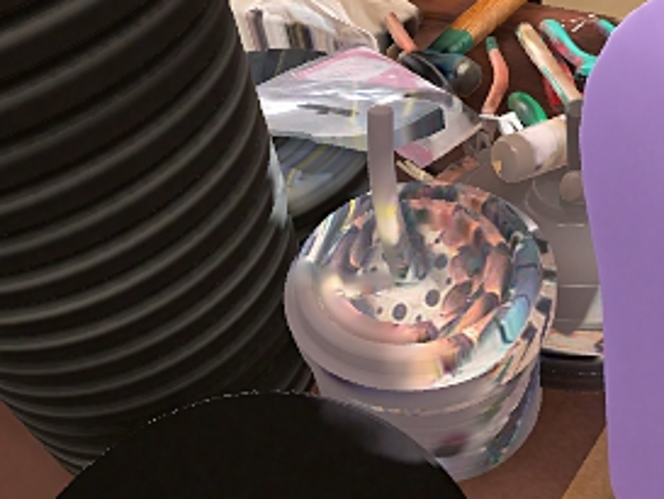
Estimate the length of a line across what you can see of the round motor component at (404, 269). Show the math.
Physical size: about 12.1 cm
Edges: (317, 226), (544, 338)
Size in the image = sqrt((544 - 317)^2 + (338 - 226)^2) = 253 px
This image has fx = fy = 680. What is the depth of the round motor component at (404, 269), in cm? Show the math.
Depth = focal length * physical size / size in the image = 680 * 12.1 / 253 = 32.5 cm
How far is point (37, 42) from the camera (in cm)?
21.5
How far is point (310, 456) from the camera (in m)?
0.278
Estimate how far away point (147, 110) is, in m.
0.250
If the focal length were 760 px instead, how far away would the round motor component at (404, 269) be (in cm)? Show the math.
Depth = focal length * physical size / size in the image = 760 * 12.1 / 253 = 36.3 cm
